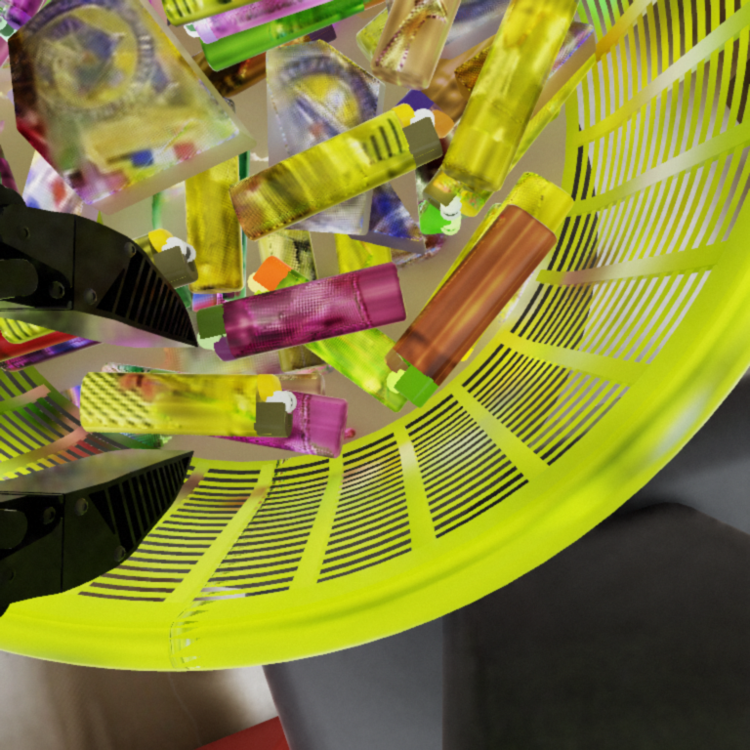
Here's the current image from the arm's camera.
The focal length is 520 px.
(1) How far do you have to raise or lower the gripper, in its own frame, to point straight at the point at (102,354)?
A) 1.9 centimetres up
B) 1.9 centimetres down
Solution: A) 1.9 centimetres up
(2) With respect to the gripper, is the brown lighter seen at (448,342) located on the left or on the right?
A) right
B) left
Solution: A) right
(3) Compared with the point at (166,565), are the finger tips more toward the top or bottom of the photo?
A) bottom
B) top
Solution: B) top
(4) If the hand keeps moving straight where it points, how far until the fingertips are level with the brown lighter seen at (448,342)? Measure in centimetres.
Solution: 1.1 centimetres.
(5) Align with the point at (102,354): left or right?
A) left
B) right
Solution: A) left
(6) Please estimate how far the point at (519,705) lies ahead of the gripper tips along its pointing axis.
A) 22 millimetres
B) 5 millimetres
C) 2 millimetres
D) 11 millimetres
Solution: A) 22 millimetres
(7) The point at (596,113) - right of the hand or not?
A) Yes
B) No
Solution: A) Yes
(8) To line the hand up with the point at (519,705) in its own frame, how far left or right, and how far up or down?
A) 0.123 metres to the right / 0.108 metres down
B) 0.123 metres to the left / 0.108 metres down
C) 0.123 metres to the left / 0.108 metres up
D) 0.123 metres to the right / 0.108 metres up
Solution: A) 0.123 metres to the right / 0.108 metres down
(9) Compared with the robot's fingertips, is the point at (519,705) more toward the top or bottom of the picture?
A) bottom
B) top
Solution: A) bottom
